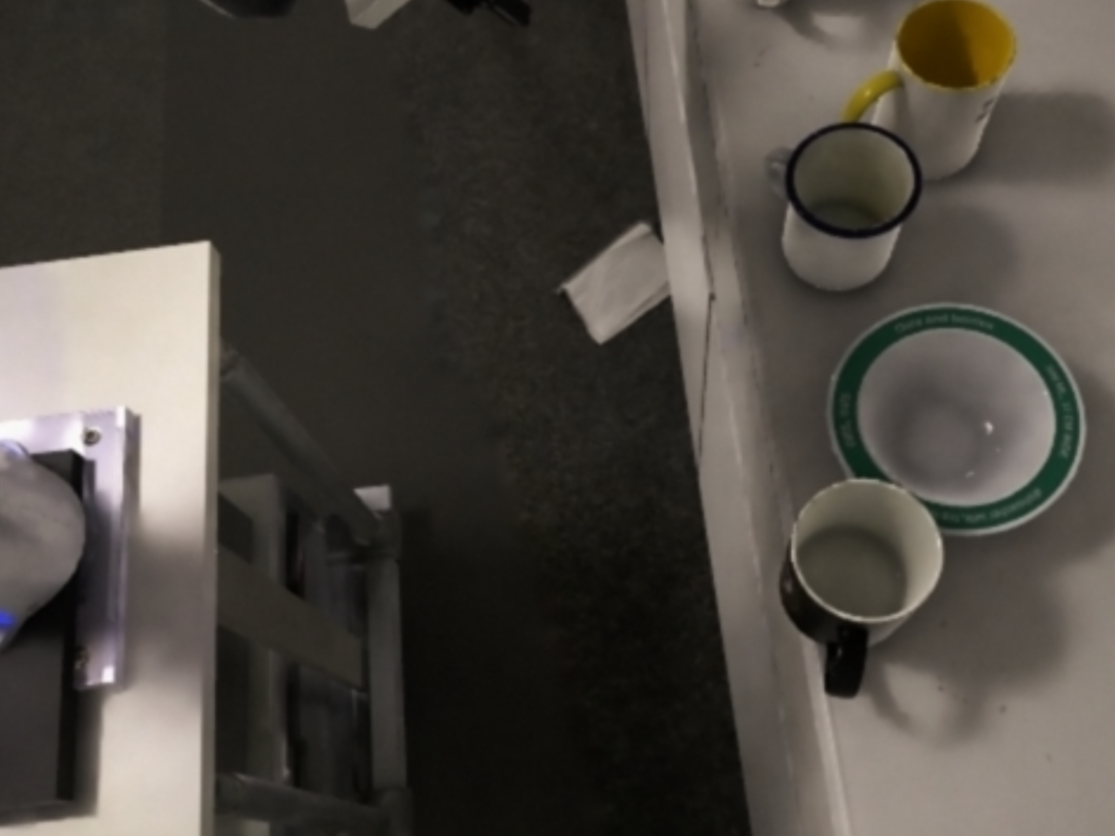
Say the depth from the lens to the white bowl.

Maybe 28.3 inches.

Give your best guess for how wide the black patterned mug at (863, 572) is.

Around 3.2 inches across.

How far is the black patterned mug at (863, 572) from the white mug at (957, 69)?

Somewhere around 15.8 inches.

